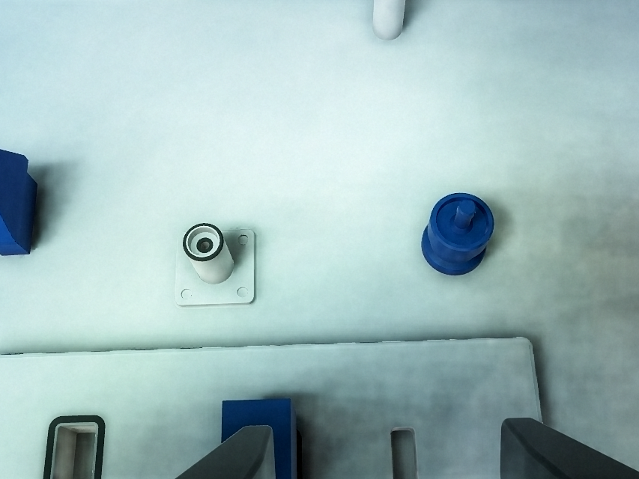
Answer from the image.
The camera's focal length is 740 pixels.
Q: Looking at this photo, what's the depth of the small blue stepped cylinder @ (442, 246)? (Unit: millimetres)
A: 153
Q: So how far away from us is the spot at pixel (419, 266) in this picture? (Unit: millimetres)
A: 166
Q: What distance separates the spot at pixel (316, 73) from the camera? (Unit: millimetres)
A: 186
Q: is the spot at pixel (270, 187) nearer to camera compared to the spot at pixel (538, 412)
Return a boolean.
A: false
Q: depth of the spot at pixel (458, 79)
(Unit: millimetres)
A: 184
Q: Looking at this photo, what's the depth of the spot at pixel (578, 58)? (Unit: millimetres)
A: 185
